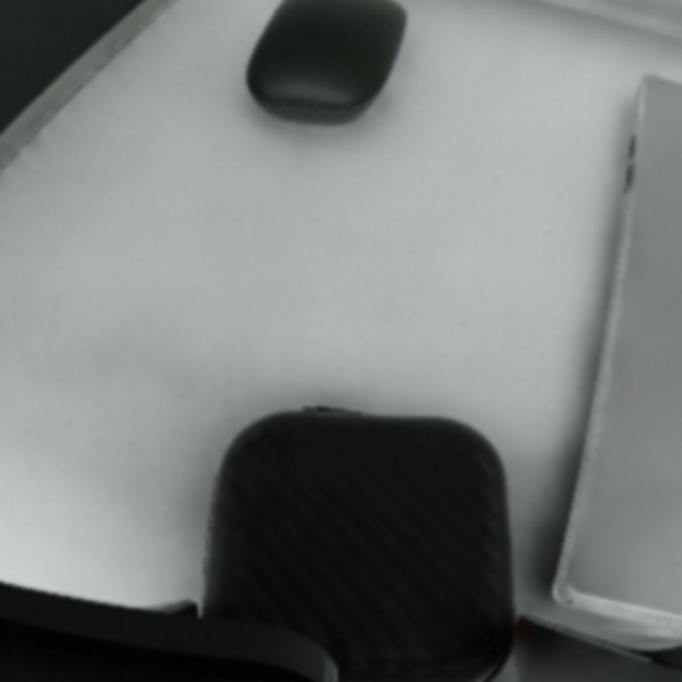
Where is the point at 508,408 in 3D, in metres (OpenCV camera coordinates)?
(0.050, 0.021, 0.201)

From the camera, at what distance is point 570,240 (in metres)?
0.238

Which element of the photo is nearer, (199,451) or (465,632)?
(465,632)

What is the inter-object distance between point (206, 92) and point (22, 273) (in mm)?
118

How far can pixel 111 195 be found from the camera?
0.249 m

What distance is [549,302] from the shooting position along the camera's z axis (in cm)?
22.3

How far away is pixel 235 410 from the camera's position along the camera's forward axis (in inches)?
7.91

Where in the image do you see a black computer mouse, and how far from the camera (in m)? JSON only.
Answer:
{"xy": [341, 72], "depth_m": 0.250}

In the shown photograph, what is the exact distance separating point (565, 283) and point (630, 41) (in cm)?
18.4

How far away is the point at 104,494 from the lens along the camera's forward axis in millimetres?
185

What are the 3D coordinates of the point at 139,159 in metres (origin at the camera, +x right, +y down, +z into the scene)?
(-0.082, -0.072, 0.260)

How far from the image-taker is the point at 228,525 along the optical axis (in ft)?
0.497

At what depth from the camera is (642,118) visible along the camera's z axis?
0.245 m

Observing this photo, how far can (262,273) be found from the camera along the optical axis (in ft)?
0.751

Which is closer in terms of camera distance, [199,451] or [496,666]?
[496,666]

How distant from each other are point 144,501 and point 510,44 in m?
0.271

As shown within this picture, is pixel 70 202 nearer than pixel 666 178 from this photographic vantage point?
No

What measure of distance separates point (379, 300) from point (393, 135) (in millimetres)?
85
